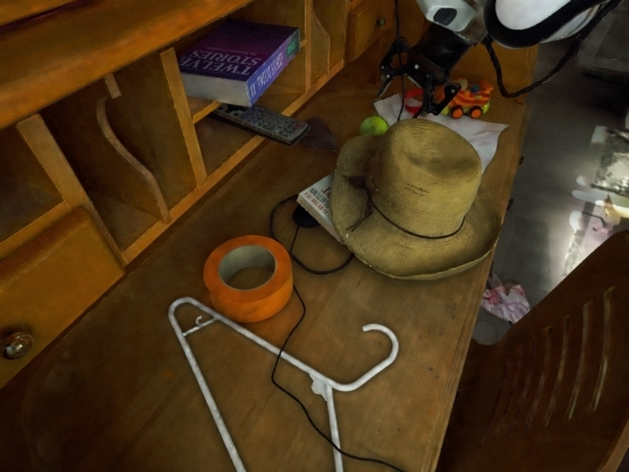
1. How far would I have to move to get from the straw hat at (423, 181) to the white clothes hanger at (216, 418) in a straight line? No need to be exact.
approx 38 centimetres
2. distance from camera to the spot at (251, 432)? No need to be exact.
42 centimetres from the camera.
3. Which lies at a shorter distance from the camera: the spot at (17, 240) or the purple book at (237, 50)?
The spot at (17, 240) is in front.
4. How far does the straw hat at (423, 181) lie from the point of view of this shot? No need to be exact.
It's about 50 centimetres away.
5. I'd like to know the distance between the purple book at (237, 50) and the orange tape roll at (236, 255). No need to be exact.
Roughly 27 centimetres.
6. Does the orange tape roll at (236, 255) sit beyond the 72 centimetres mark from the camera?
No.
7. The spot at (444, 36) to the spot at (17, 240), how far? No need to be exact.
Around 60 centimetres.
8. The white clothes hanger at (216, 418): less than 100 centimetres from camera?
Yes.
